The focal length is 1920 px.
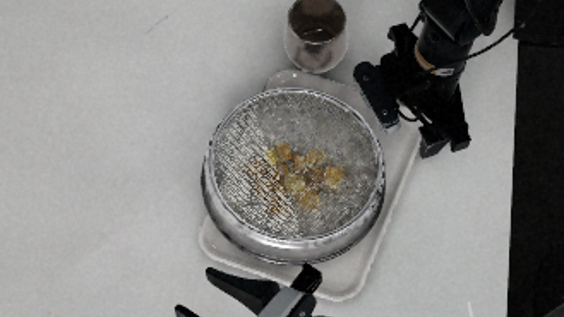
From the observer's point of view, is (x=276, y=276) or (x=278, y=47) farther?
(x=278, y=47)

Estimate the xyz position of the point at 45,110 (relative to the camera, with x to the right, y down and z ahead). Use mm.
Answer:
(-272, -55, 2218)

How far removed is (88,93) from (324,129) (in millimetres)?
278

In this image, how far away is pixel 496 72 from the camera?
224.1cm

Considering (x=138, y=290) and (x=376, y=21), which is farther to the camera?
(x=376, y=21)

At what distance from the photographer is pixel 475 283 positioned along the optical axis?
6.933 ft

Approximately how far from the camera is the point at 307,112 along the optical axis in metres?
2.213

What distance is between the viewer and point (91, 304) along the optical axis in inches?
82.79

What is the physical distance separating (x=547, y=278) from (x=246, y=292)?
1037 millimetres

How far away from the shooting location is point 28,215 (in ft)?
7.068

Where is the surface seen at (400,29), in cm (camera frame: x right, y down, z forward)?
(13.3, -14.5, 215.8)

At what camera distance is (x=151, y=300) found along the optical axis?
210.5 cm

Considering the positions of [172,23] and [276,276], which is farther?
[172,23]

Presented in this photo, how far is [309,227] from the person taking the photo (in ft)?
6.856

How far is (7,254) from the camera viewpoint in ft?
6.993

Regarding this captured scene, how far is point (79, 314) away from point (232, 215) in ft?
0.653

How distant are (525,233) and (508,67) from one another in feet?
2.534

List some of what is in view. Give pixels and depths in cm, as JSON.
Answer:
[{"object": "silver sieve", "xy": [287, 252], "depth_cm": 209.5}, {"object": "silver cup", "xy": [306, 33], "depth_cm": 225.5}]
